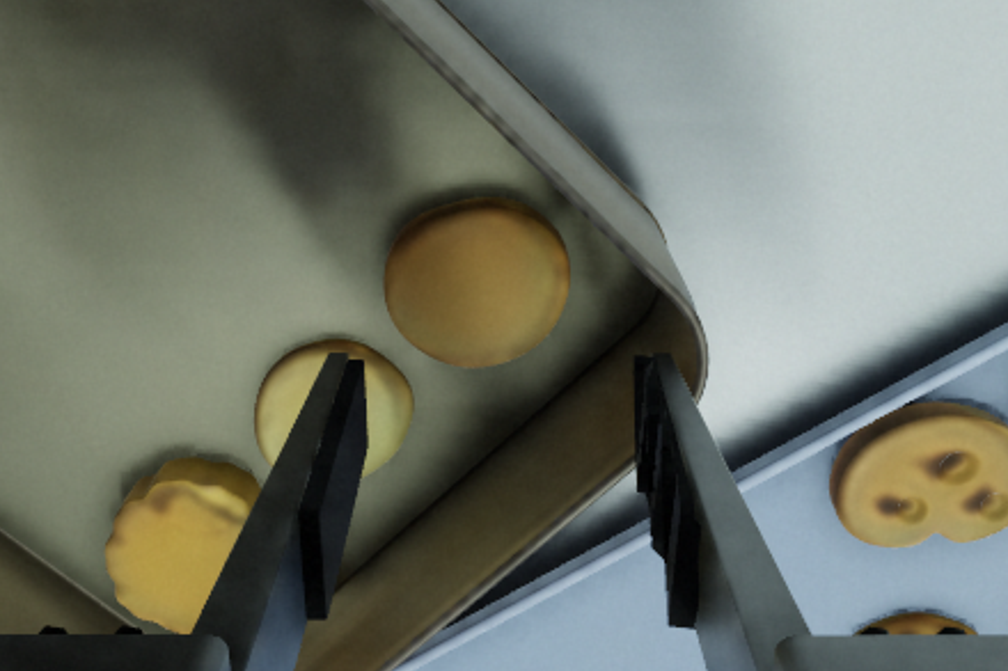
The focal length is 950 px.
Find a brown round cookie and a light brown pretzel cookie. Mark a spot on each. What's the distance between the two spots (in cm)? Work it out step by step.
Brown round cookie: at (518, 266), depth: about 21.9 cm
Light brown pretzel cookie: at (945, 466), depth: about 23.9 cm
Gap in the image plane: about 11.9 cm
Depth gap = 23.9 - 21.9 = 2.0 cm
Total distance = sqrt(gap in the image plane^2 + depth gap^2) = sqrt(11.9^2 + 2.0^2) = 12.1 cm
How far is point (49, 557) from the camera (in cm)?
25.7
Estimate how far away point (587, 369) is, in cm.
23.9
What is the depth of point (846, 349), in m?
0.242
